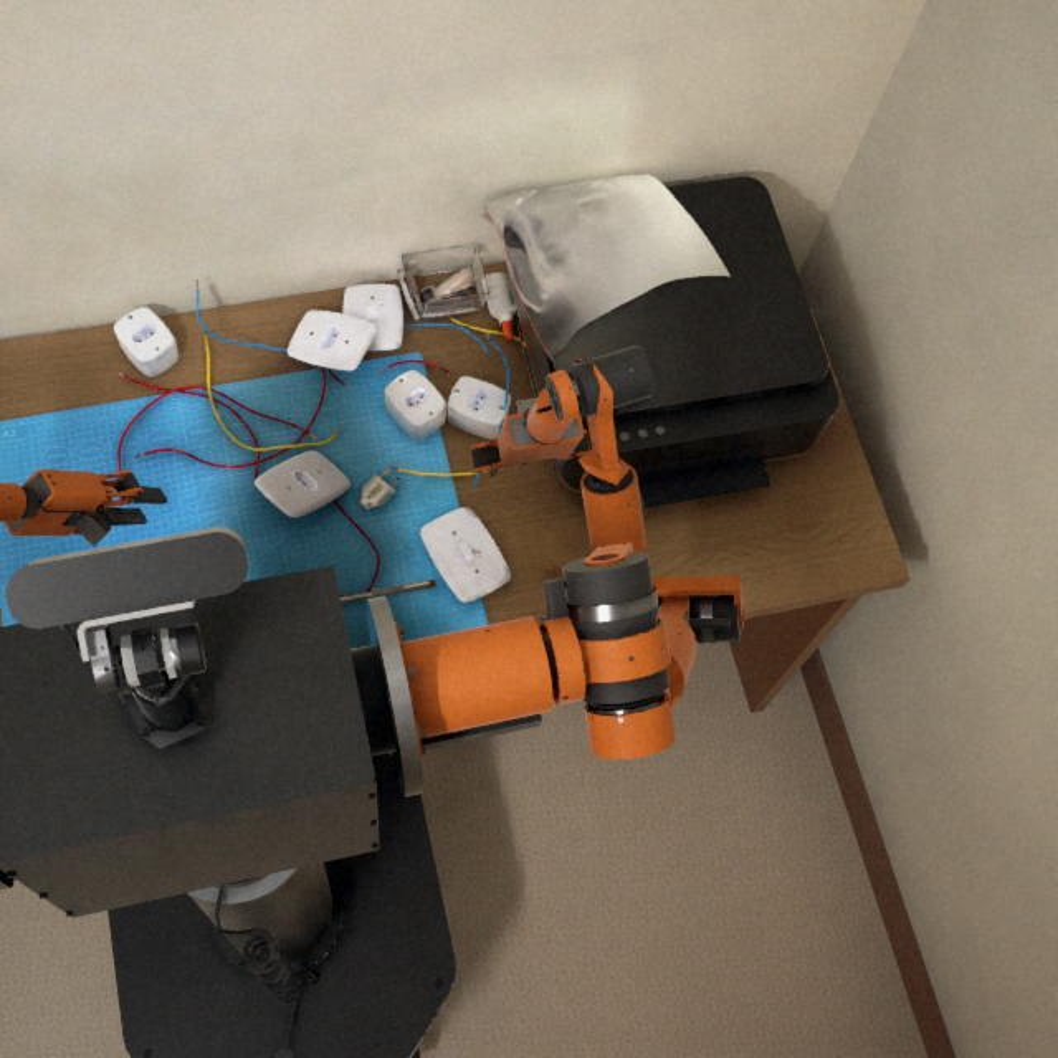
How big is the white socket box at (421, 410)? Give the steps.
True size ≈ 8.9 cm
Edges: (392, 382), (438, 427)
Size in pixels = √((438 − 392)² + (427 − 382)²) = 64 px
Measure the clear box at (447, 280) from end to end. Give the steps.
True size ≈ 12.2 cm
Edges: (401, 288), (485, 275)
Size in pixels = √((485 − 401)² + (288 − 275)²) = 85 px
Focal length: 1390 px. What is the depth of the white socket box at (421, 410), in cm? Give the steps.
Distance = focal length × true size ÷ size in pixels = 1390 × 8.9 ÷ 64 = 193.3 cm
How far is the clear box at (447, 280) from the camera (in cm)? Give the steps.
Distance = focal length × true size ÷ size in pixels = 1390 × 12.2 ÷ 85 = 199.5 cm
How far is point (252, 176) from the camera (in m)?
1.755
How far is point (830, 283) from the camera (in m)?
2.201
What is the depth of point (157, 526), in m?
1.840
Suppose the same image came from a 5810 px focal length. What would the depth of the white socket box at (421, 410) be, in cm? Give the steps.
Distance = focal length × true size ÷ size in pixels = 5810 × 8.9 ÷ 64 = 808.0 cm
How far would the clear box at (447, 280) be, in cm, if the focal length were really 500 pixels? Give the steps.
Distance = focal length × true size ÷ size in pixels = 500 × 12.2 ÷ 85 = 71.8 cm
